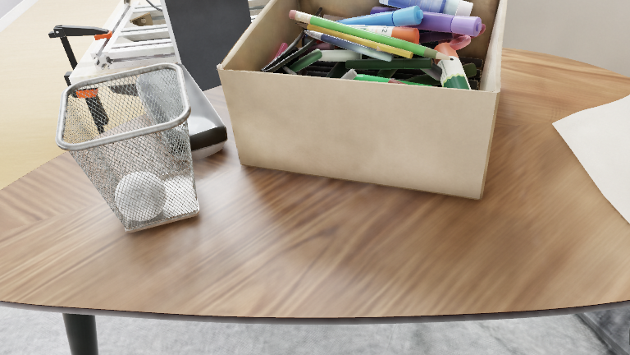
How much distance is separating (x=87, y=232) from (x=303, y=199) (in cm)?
19.2

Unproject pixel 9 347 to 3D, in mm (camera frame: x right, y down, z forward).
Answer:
(-529, 293, 955)

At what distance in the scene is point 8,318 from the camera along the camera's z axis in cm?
100.9

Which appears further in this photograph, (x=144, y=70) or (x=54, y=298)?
(x=144, y=70)

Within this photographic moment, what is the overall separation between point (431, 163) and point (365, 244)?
0.292ft

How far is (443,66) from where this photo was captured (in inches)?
20.41

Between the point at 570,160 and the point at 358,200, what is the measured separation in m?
0.197

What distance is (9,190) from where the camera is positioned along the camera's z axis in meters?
0.537

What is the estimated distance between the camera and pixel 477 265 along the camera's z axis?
41.9 cm

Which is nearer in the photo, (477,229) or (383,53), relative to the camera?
(477,229)

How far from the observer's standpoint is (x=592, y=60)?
190.1 cm

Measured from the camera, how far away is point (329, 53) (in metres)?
0.555

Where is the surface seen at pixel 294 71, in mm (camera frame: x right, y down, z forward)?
(-21, -108, 559)

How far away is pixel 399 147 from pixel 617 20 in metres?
1.704

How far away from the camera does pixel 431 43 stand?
589 millimetres

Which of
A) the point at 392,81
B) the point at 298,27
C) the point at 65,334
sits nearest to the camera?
the point at 392,81

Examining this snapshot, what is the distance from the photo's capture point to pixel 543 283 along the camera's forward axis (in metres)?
0.402
